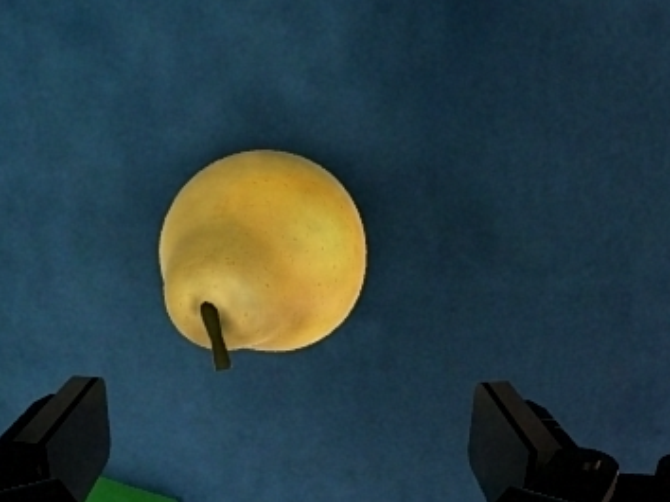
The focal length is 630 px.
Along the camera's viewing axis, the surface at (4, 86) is 23.0 cm out.
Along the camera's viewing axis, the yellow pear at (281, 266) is 18.5 cm out.
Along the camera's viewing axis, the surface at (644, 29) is 24.1 cm out.
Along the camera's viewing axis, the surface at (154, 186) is 24.9 cm out.
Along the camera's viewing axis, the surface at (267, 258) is 18.3 cm out.
